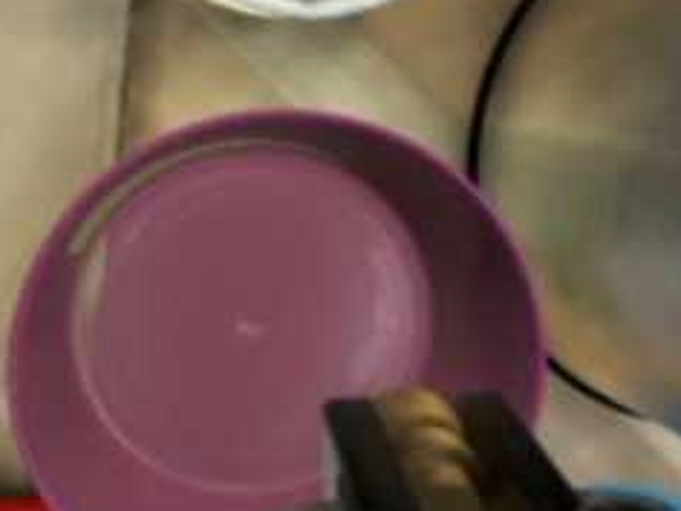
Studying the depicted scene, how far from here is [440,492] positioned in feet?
0.483

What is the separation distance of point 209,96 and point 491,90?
76 millimetres

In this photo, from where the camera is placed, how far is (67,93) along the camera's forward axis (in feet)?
0.932

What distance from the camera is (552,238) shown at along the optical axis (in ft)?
0.942

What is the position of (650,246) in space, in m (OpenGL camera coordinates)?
(0.062, 0.002, -0.247)

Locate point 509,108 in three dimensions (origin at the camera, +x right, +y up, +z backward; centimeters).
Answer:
(4.3, 3.8, -30.8)

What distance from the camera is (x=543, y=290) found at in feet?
0.992

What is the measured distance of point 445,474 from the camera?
0.150 meters

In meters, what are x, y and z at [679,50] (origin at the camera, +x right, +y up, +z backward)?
(0.068, 0.042, -0.246)

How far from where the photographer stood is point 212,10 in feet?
0.992

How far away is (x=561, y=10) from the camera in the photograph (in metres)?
0.301

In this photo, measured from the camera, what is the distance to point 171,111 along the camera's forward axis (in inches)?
11.99

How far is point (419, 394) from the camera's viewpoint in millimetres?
167
